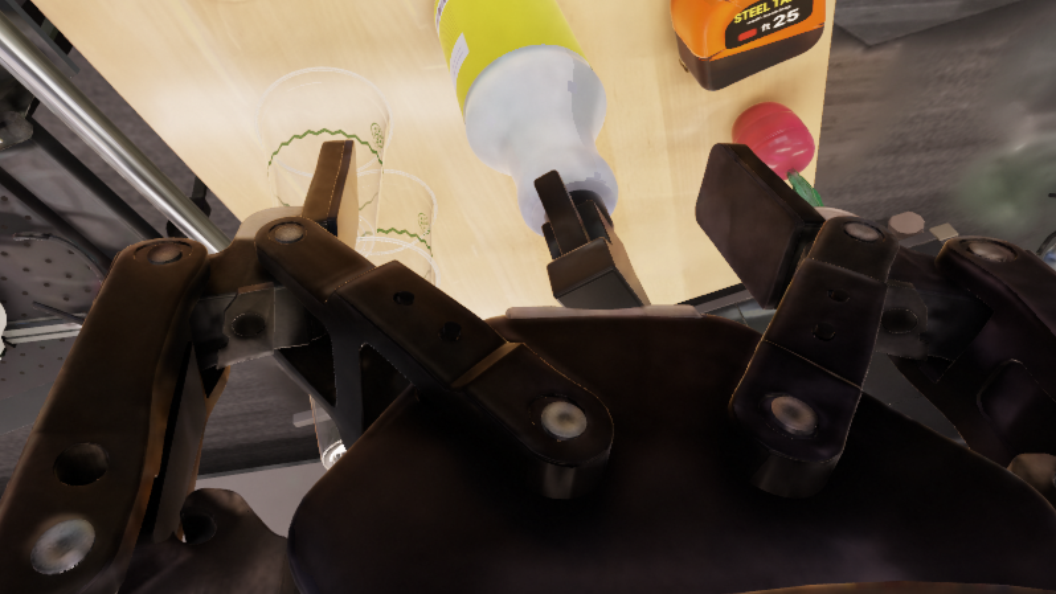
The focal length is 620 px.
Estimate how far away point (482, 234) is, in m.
0.535
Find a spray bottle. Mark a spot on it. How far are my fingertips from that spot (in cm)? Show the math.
Where the fingertips would meet: at (521, 157), depth: about 16.3 cm
Spray bottle: at (518, 27), depth: about 29.2 cm
Ahead = object depth - fingertip depth = 29.2 - 16.3 = 12.9 cm
Right of the fingertips: about 1.5 cm
Down from the fingertips: about -7.5 cm
Straight-line distance = sqrt(ahead^2 + right^2 + down^2) = sqrt(12.9^2 + 1.5^2 + (-7.5)^2) = 15.0 cm
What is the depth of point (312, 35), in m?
0.380
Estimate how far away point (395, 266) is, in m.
0.090
